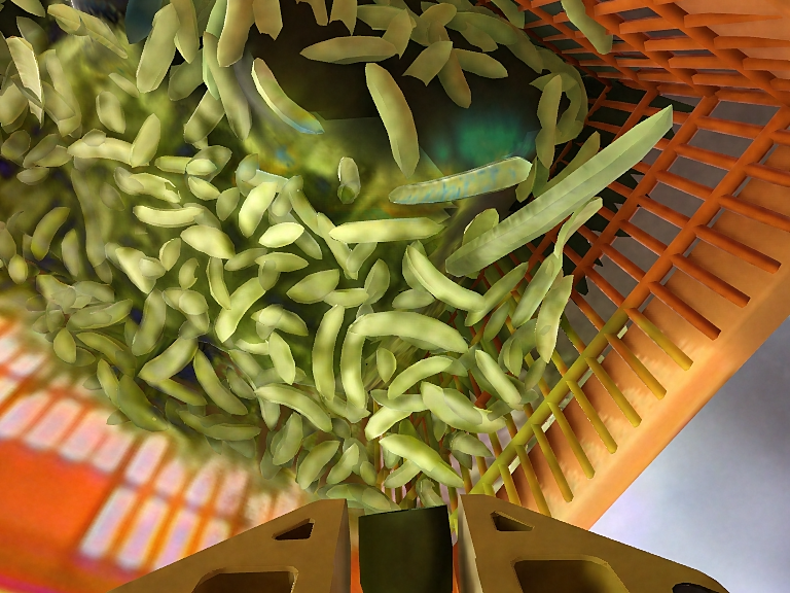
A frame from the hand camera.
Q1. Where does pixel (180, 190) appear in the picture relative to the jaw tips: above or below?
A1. Above

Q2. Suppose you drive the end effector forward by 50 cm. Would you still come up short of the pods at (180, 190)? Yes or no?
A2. No

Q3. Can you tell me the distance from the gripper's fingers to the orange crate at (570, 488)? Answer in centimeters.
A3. 16.3

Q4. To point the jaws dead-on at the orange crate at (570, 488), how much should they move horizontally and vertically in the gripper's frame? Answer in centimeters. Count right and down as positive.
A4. (7.2, 9.9)

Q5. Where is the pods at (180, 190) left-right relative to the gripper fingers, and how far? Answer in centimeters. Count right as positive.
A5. -11.3

